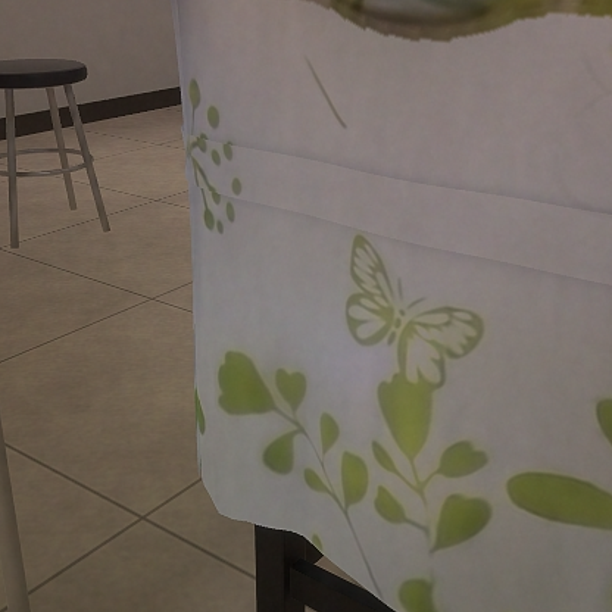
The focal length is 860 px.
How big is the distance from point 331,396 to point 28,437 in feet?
3.119

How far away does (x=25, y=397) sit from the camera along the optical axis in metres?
1.584

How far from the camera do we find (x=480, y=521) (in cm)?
59.3

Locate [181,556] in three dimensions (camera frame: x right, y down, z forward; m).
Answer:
(-0.170, 0.343, 1.176)

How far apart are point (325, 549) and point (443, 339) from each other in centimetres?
23.6

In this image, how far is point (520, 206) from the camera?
20.43 inches

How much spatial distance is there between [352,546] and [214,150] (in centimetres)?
32.7

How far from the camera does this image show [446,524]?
600 millimetres

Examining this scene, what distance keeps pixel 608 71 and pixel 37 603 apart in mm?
942

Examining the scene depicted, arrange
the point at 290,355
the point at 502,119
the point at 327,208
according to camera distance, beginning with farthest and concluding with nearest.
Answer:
the point at 290,355 > the point at 327,208 > the point at 502,119

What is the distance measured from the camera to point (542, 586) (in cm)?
58.5

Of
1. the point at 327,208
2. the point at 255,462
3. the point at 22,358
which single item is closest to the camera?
the point at 327,208

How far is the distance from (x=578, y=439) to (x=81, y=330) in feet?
4.847

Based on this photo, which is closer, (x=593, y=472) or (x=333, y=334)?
(x=593, y=472)

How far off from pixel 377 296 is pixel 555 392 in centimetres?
13.6

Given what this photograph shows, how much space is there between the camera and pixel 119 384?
1.634 m

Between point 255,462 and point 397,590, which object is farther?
point 255,462

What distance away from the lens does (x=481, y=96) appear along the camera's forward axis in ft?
1.691

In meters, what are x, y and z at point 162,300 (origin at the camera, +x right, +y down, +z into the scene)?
(-0.336, -0.012, 2.018)

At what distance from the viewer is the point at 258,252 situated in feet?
2.192

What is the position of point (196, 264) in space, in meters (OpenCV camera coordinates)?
(-0.094, -0.036, 0.736)

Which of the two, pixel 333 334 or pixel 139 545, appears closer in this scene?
pixel 333 334

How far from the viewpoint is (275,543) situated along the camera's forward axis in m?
0.867
